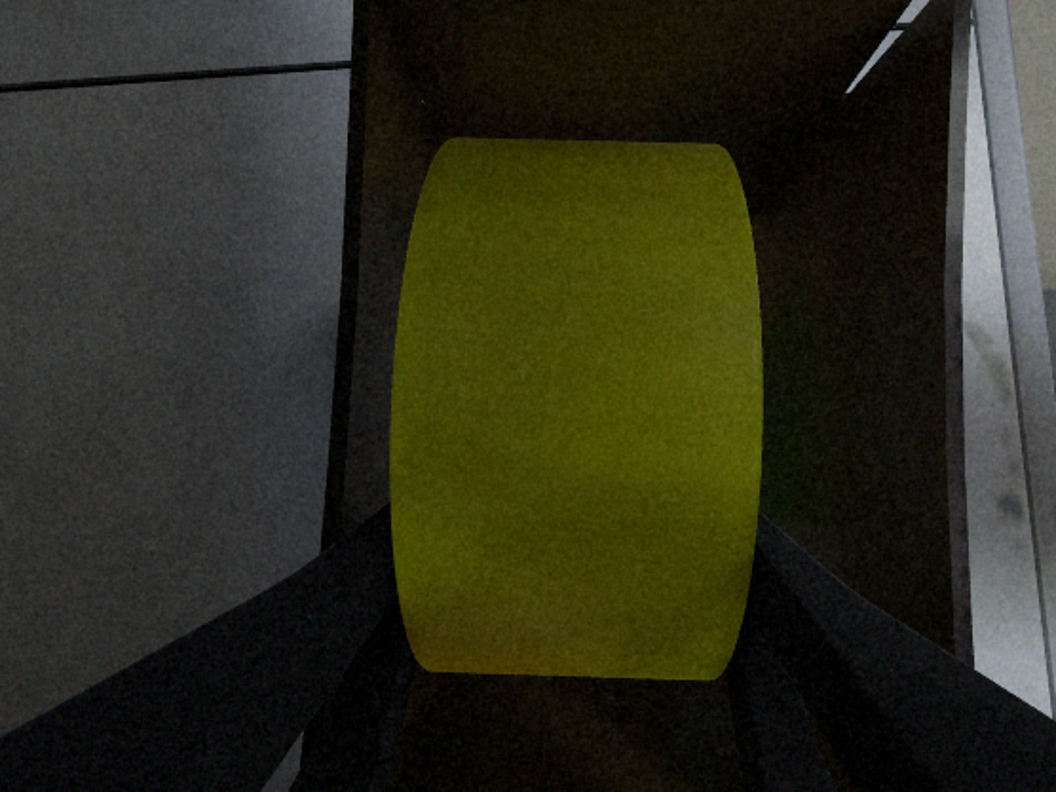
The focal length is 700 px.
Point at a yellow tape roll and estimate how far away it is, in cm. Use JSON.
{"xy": [528, 264], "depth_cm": 9.1}
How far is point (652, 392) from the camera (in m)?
0.086
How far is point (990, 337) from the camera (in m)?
0.241
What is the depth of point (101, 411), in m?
0.253
